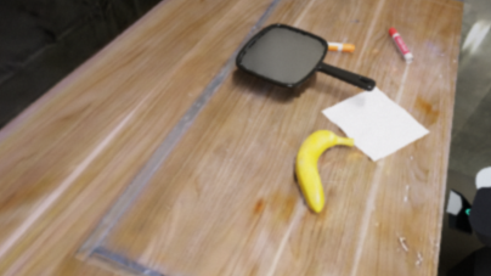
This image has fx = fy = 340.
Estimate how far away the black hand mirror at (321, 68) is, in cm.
67.2
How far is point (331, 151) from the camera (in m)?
0.607
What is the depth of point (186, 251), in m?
0.477
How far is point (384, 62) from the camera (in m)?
0.779
